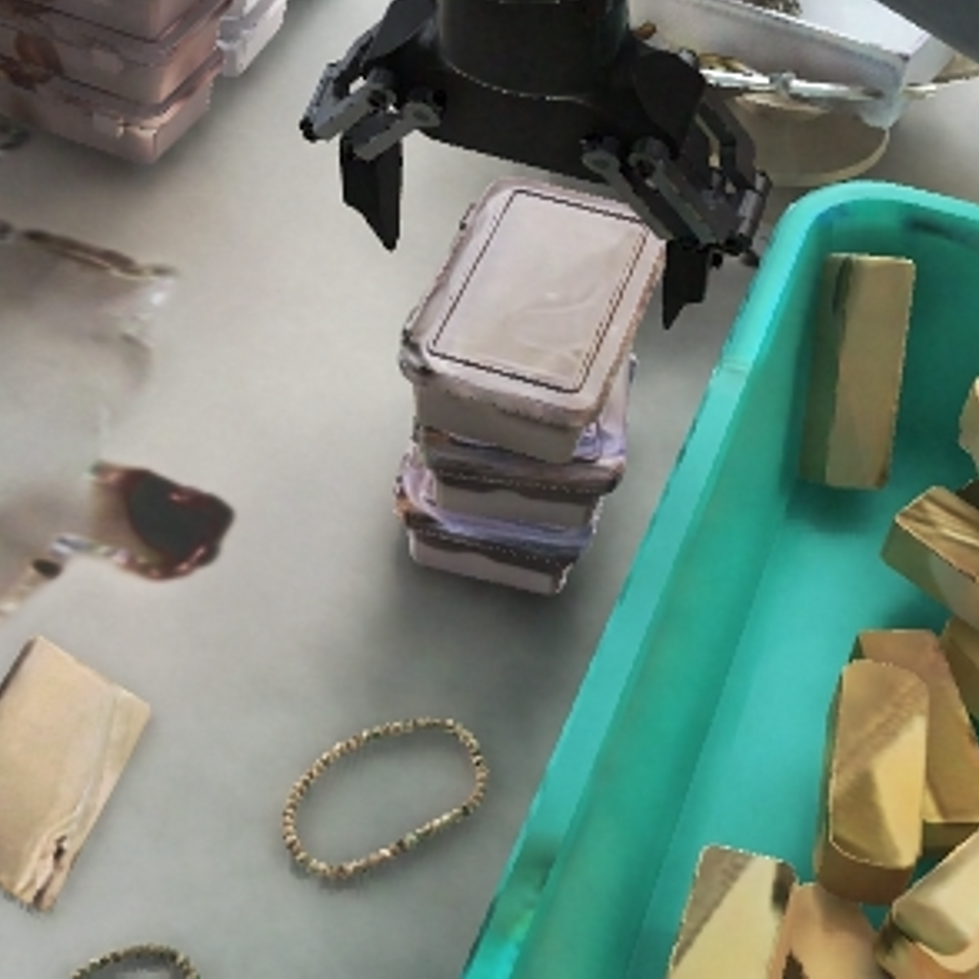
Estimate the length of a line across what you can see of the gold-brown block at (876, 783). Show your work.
Real size ≈ 2.9 cm
Opposite edges: (822, 778), (925, 788)
Size in pixels = √((925 - 822)² + (788 - 778)²) = 103 px
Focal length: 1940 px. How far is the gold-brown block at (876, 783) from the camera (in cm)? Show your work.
Distance = focal length × real size / size in pixels = 1940 × 2.9 / 103 = 54.6 cm
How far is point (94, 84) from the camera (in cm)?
83.4
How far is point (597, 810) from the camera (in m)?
0.511
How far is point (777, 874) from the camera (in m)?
0.540
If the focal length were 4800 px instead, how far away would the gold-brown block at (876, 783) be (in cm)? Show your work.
Distance = focal length × real size / size in pixels = 4800 × 2.9 / 103 = 135.1 cm
